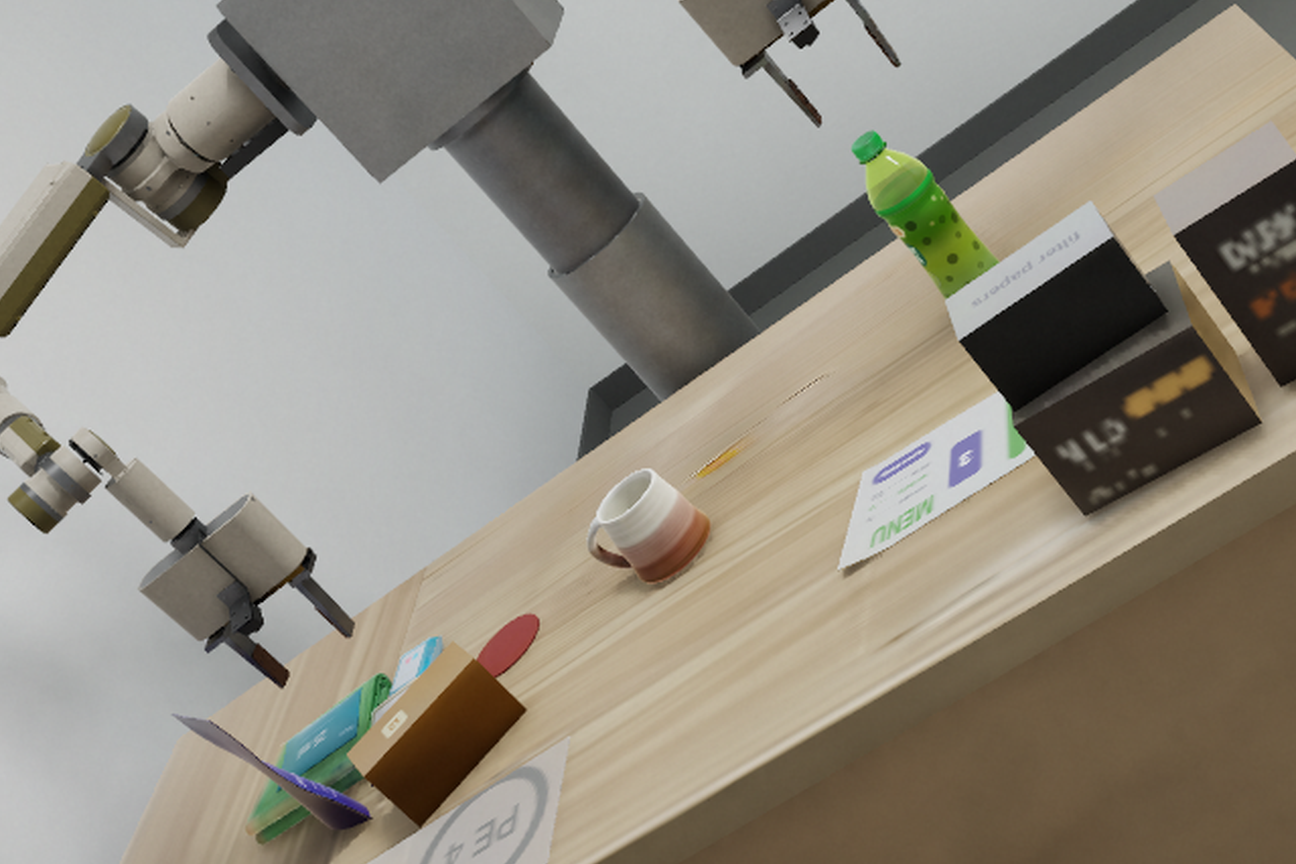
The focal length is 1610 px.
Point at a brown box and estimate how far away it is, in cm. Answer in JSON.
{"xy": [457, 712], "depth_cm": 154.6}
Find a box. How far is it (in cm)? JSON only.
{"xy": [1077, 291], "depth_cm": 115.1}
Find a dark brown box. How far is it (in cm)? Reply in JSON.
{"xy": [1264, 224], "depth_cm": 111.4}
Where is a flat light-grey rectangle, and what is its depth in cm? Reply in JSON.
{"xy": [428, 860], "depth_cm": 147.5}
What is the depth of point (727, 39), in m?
1.484
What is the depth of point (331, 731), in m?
1.764
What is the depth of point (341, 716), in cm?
177.3
